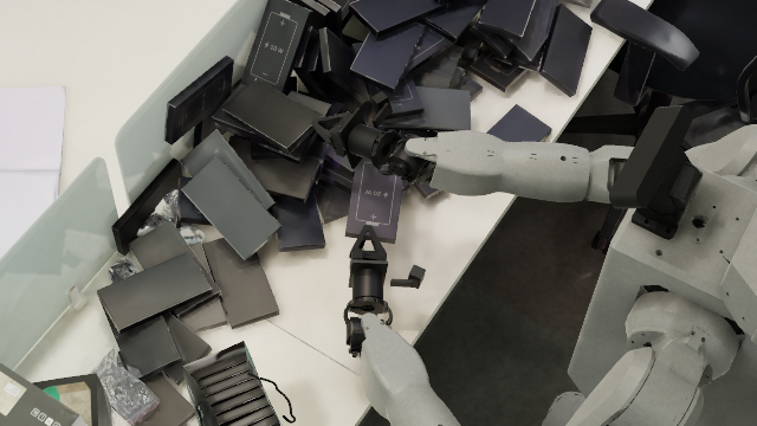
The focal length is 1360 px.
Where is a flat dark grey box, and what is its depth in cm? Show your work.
Pixel: (155, 283)
Endpoints: (107, 312), (200, 271)
Span in pixels = √((200 − 107)² + (312 − 271)²) = 102 px
Actual span ≈ 18.9 cm
Distance from the camera = focal length × actual span ÷ span in pixels = 1360 × 18.9 ÷ 102 = 252.0 cm
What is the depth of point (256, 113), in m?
2.594
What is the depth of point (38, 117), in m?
2.784
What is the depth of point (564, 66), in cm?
284.4
